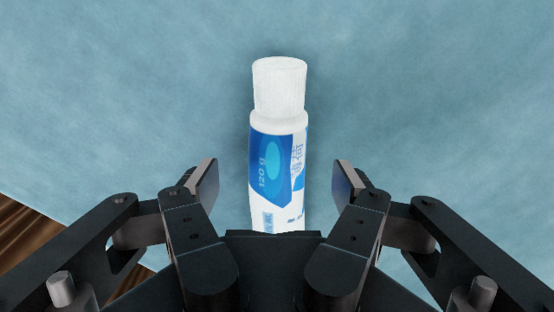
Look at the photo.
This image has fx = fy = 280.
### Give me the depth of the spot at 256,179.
around 6.9 inches

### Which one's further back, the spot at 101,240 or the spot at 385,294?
the spot at 101,240

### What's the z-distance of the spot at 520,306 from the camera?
around 2.5 inches

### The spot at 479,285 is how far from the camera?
around 2.7 inches

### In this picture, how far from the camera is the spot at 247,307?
around 2.5 inches

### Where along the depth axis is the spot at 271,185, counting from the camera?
around 6.8 inches

